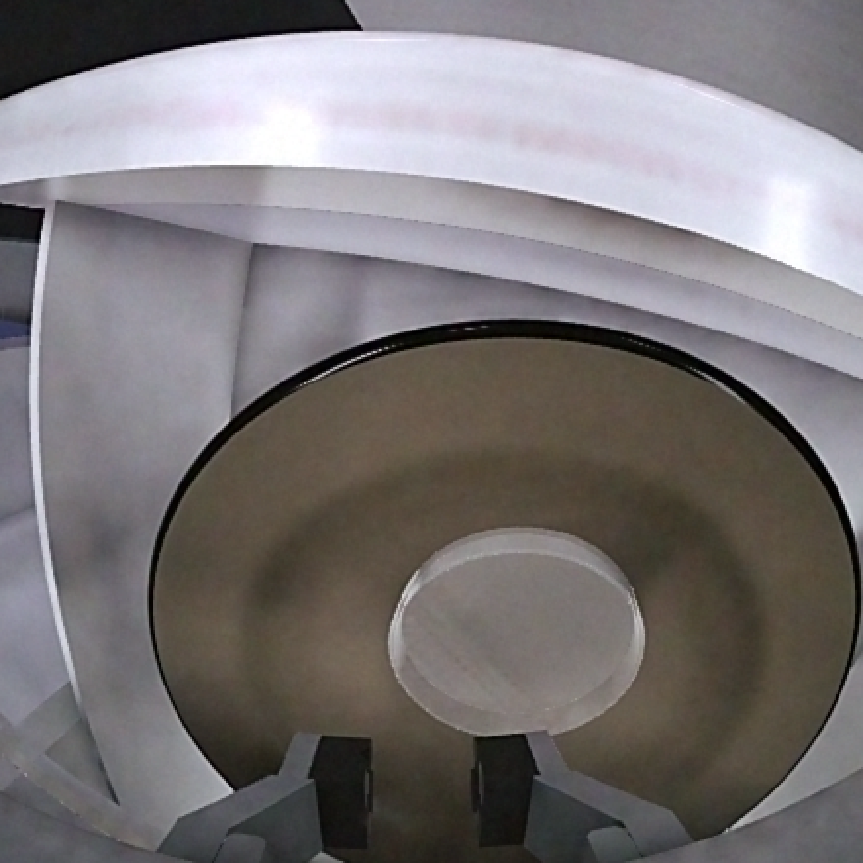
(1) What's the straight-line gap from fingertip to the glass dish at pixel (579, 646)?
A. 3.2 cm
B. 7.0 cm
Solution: B.
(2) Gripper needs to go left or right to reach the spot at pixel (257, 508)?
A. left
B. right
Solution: A.
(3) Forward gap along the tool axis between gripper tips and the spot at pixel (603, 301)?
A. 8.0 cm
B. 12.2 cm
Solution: A.
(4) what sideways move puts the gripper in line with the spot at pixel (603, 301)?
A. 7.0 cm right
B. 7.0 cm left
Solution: A.
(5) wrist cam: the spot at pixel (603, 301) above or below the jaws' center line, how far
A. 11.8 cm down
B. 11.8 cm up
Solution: B.
